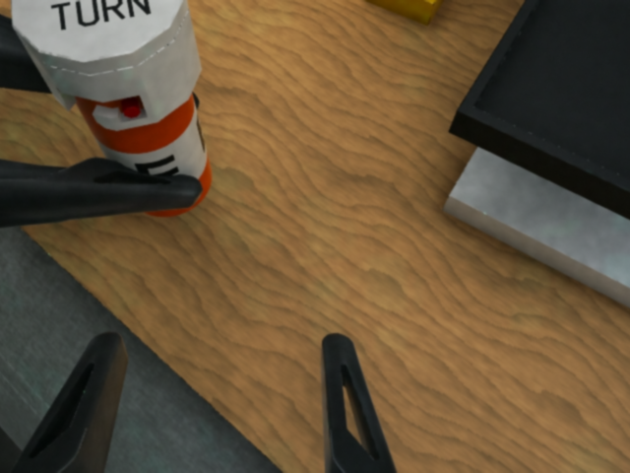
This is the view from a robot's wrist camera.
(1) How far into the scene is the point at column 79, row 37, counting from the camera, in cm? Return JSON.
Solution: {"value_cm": 9.9}
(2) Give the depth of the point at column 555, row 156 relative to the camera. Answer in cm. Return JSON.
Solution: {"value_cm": 12.4}
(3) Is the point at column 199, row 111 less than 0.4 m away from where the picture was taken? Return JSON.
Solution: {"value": true}
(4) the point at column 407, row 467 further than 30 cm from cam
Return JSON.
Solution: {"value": false}
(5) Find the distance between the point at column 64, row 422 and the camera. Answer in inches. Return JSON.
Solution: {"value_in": 3.6}
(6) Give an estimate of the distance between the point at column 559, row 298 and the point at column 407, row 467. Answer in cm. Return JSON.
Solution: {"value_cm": 7.4}
